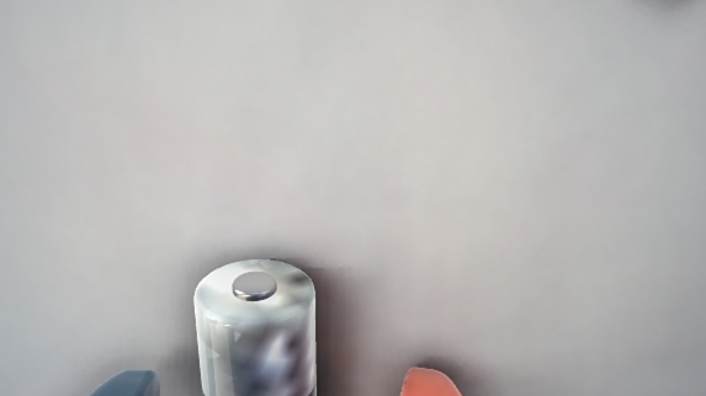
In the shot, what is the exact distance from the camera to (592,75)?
0.088 meters

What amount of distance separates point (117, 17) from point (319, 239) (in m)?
0.035

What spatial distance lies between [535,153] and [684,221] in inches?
0.78

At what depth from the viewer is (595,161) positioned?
9.3 cm

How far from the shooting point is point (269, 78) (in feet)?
0.300

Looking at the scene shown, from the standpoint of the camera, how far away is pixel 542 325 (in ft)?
0.340

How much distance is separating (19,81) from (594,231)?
6.9 centimetres

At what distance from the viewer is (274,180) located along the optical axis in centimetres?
9.7

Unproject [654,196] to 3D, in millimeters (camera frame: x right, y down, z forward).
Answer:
(35, 0, 94)

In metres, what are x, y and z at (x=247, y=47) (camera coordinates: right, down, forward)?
(-0.012, -0.017, 0.090)

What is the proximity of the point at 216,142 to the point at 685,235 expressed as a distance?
0.184 ft

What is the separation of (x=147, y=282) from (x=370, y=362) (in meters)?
0.031

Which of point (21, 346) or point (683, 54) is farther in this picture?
point (21, 346)

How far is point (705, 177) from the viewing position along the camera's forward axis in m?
0.093

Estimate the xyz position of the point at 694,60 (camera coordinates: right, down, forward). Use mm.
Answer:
(36, -15, 87)

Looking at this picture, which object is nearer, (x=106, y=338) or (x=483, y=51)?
(x=483, y=51)

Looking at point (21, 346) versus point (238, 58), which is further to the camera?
point (21, 346)

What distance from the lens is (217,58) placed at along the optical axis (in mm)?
91

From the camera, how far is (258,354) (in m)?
0.092

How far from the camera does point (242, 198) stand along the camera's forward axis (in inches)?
3.89

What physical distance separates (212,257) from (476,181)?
34 mm
